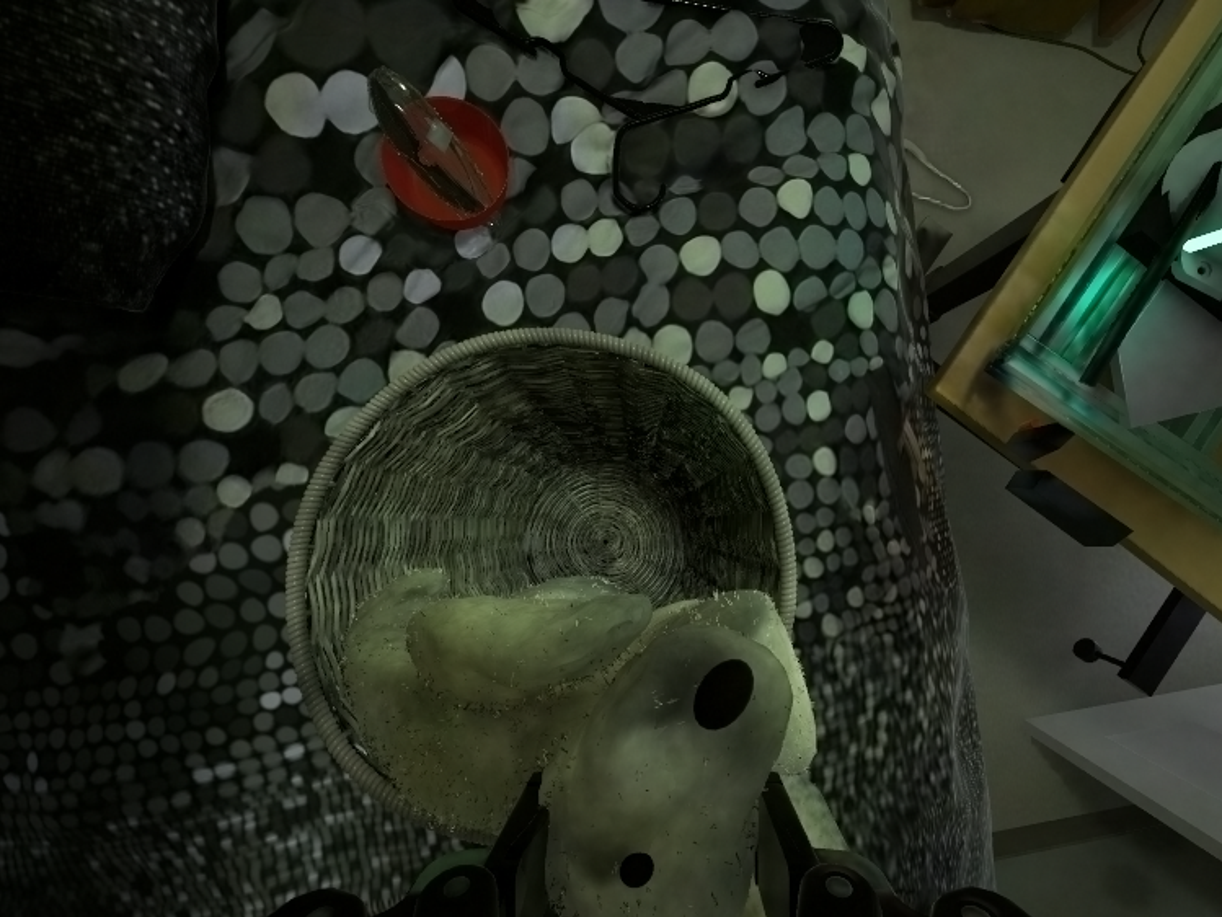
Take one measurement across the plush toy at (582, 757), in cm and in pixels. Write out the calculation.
Physical size: about 14.4 cm
Edge pixels: (372, 748), (808, 767)
Size in the image = sqrt((808 - 372)^2 + (767 - 748)^2) = 436 px
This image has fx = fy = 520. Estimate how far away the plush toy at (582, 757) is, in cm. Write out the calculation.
Depth = focal length * physical size / size in the image = 520 * 14.4 / 436 = 17.2 cm
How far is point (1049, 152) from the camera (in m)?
1.403
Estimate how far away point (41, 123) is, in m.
0.409
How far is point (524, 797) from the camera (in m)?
0.113
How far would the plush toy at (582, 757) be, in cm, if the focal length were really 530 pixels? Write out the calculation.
Depth = focal length * physical size / size in the image = 530 * 14.4 / 436 = 17.5 cm
